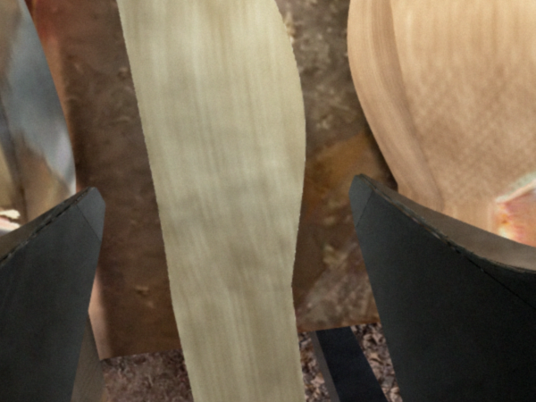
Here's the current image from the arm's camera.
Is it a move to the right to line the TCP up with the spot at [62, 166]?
no
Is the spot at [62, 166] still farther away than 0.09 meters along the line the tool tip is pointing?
no
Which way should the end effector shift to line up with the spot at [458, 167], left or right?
right
